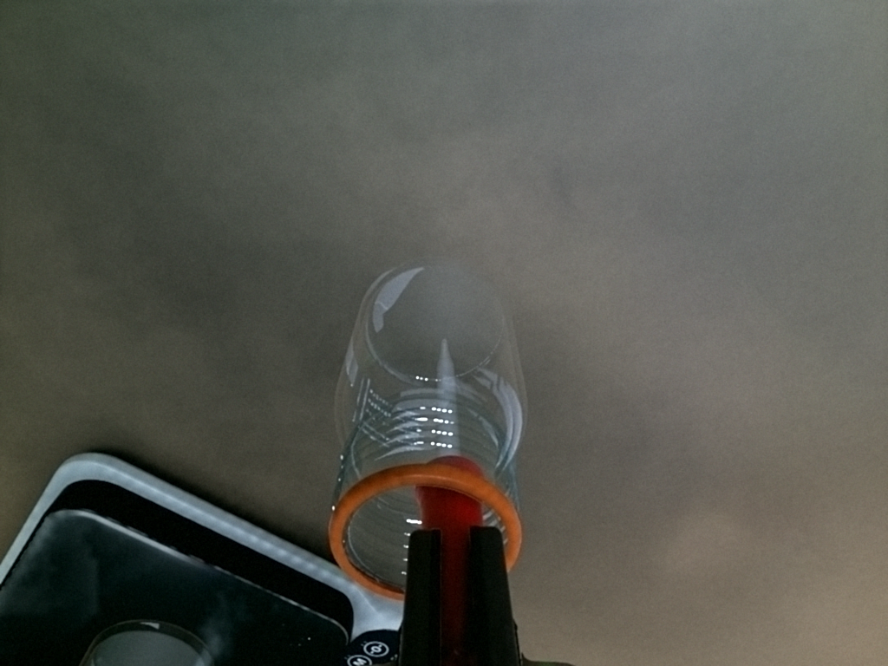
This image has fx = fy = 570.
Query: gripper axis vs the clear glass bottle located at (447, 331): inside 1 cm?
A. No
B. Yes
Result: A
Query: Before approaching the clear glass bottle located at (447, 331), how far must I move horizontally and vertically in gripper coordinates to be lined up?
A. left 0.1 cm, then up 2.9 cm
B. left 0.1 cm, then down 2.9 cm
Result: A
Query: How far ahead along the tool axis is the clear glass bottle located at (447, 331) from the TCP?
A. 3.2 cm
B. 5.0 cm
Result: B
